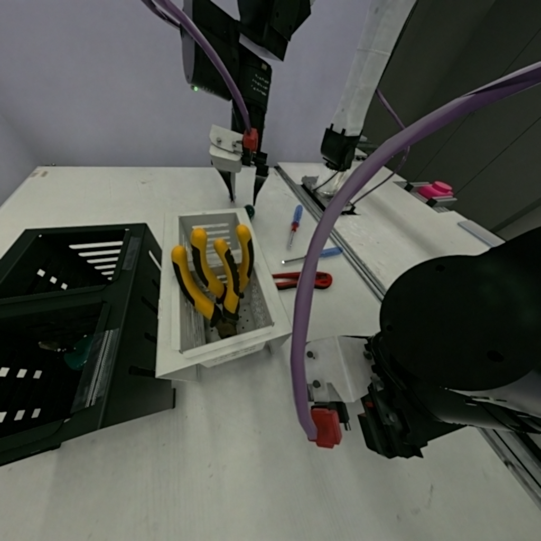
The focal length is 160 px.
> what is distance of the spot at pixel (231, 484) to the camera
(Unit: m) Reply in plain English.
In this image, the depth of the spot at pixel (231, 484) is roughly 0.168 m.
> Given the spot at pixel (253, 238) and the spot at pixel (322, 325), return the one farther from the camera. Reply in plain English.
Seen from the camera, of the spot at pixel (253, 238) and the spot at pixel (322, 325) the further one is the spot at pixel (322, 325).
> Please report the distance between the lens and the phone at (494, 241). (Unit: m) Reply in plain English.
In this image, the depth of the phone at (494, 241) is roughly 0.539 m.
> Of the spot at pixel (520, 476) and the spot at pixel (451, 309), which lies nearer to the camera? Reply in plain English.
In this photo, of the spot at pixel (520, 476) and the spot at pixel (451, 309), the one closer to the camera is the spot at pixel (451, 309).
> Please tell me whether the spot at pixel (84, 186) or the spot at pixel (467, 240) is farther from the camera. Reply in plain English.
Between the spot at pixel (84, 186) and the spot at pixel (467, 240), the greater distance from the camera belongs to the spot at pixel (467, 240).
